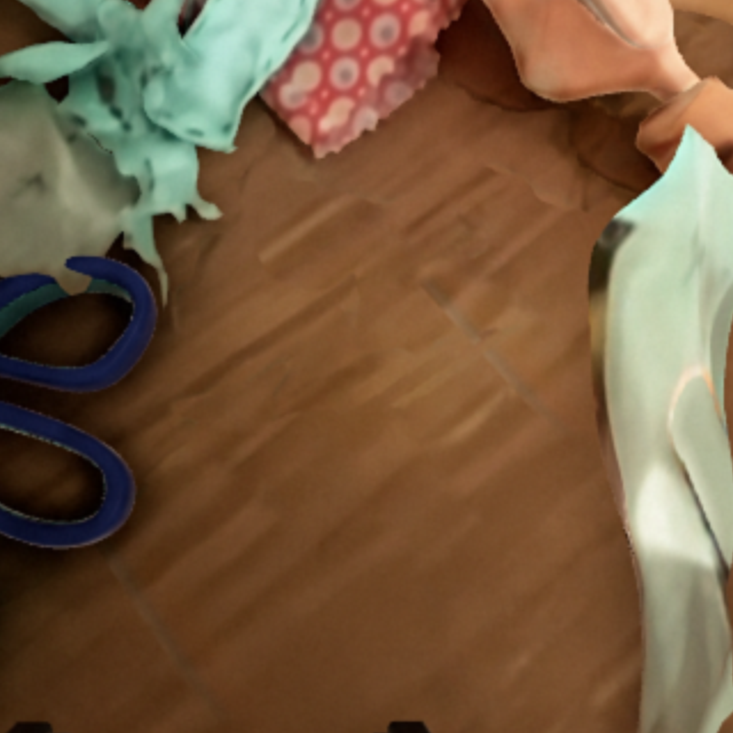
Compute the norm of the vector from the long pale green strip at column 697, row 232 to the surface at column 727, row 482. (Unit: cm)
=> 6.4 cm
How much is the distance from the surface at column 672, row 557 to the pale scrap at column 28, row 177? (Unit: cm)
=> 19.8 cm
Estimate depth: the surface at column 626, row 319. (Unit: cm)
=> 14.4 cm
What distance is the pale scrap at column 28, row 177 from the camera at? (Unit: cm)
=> 15.2 cm
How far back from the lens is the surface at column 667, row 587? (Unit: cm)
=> 14.5 cm
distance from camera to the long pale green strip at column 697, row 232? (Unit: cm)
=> 15.2 cm
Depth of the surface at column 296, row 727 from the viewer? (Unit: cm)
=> 13.5 cm
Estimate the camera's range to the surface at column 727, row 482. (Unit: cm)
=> 16.2 cm
